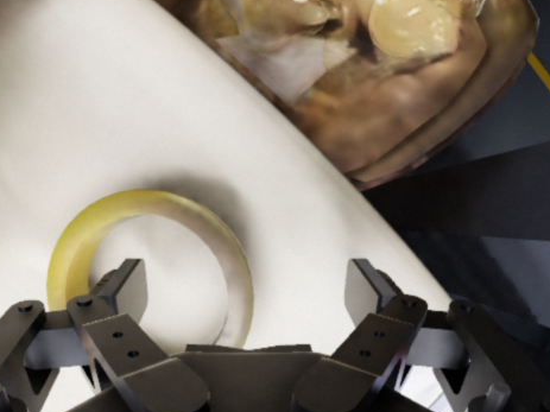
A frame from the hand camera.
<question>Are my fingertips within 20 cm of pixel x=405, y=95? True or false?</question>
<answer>False</answer>
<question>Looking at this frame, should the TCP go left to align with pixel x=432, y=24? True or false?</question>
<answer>False</answer>
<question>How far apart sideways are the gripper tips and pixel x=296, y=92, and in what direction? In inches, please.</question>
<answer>Right by 3.0 in</answer>
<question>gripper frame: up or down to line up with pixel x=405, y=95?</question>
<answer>Up</answer>
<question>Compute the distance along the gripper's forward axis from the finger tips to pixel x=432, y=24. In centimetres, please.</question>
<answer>30.6 cm</answer>
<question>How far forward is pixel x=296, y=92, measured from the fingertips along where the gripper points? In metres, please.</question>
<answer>0.399 m</answer>
